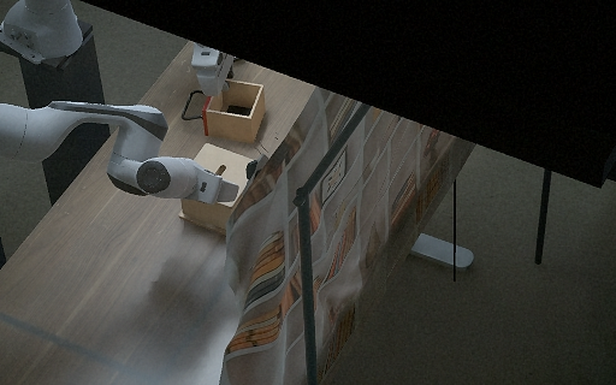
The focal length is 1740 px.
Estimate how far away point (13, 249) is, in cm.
512.8
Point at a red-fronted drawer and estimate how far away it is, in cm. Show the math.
Pixel: (214, 113)
Endpoints: (219, 138), (229, 79)
Span in the image = sqrt((229 - 219)**2 + (138 - 79)**2) = 60 px
True span ~ 14.5 cm
Depth = focal length * true span / span in the image = 1740 * 14.5 / 60 = 420.5 cm
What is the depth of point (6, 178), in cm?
531.2
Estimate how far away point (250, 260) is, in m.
3.12
